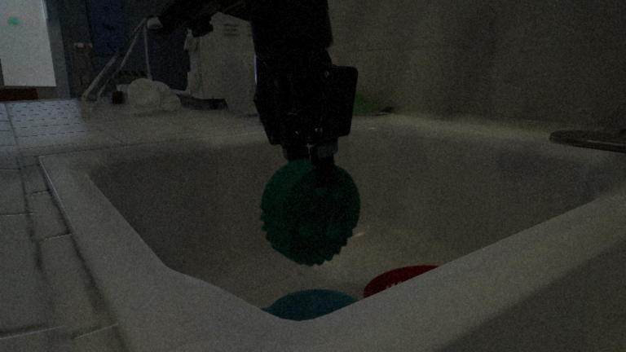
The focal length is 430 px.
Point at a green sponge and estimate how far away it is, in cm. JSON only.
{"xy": [311, 233], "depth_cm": 39.8}
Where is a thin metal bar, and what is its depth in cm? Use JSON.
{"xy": [111, 78], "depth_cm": 114.8}
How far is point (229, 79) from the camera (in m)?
0.812
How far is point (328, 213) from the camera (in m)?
0.406
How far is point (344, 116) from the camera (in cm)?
36.7
